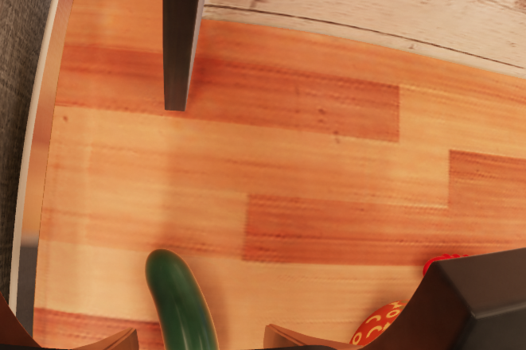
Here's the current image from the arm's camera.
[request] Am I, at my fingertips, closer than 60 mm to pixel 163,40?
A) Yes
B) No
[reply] B
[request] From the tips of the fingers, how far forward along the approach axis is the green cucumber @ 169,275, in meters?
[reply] 0.023 m
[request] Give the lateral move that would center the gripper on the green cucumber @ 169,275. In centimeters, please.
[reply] Left by 1.1 cm
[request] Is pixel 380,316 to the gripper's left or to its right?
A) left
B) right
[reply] B
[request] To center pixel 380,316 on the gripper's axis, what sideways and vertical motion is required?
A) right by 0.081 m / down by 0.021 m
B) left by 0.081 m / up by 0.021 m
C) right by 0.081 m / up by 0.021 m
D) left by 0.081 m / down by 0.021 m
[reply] A
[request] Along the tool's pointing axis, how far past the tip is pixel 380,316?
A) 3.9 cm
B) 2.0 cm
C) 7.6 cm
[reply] B
